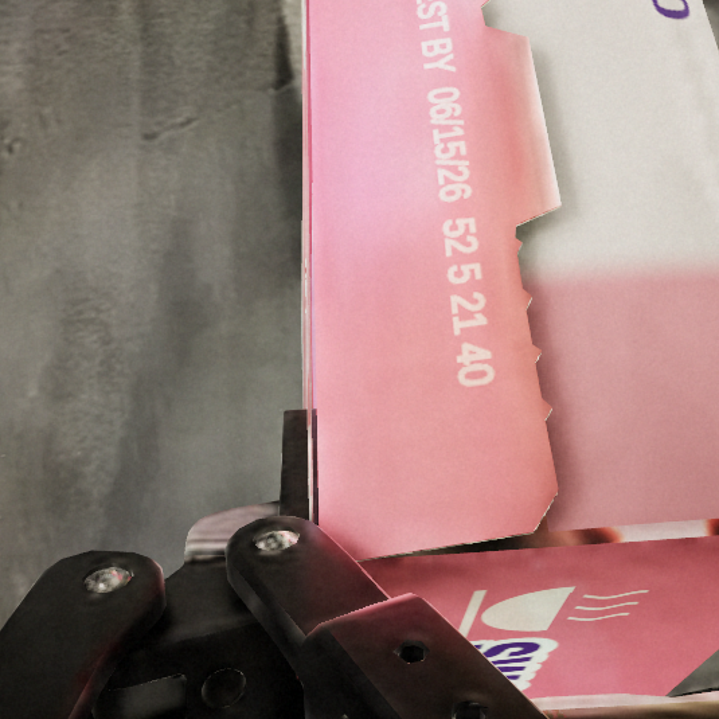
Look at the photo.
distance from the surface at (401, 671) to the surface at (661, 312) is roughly 3 in
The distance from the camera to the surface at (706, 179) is 6 in.
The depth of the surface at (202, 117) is 17 in.
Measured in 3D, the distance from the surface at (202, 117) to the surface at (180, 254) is 3 in.
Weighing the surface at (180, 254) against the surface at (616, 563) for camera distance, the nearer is the surface at (616, 563).
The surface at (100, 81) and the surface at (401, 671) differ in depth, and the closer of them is the surface at (401, 671).
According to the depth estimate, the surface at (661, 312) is 5 in from the camera.
